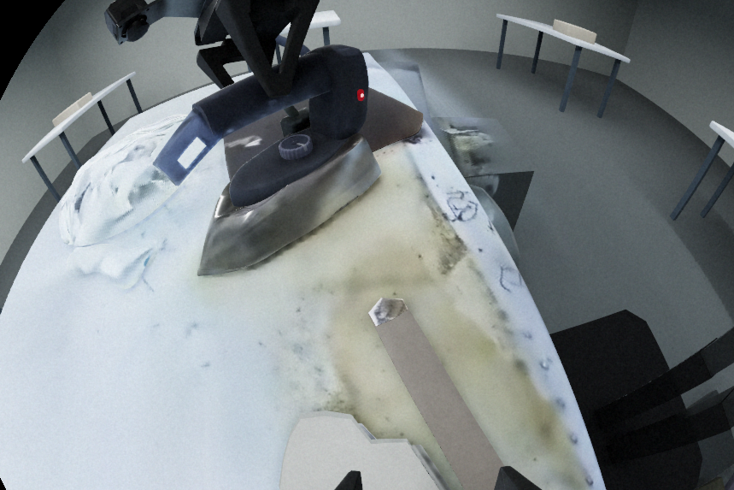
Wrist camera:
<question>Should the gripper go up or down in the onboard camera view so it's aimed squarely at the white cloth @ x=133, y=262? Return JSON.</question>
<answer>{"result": "up"}</answer>
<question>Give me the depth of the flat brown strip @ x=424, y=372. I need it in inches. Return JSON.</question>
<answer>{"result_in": 6.7}</answer>
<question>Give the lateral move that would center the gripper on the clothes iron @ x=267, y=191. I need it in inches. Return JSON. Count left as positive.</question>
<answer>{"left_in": 4.2}</answer>
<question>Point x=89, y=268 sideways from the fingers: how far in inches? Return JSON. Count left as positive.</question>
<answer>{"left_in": 13.9}</answer>
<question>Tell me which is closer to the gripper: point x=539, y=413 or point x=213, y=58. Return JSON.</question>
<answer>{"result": "point x=539, y=413"}</answer>
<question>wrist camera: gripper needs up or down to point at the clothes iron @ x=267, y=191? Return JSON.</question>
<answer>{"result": "up"}</answer>
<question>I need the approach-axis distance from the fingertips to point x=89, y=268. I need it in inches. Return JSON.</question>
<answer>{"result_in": 5.7}</answer>
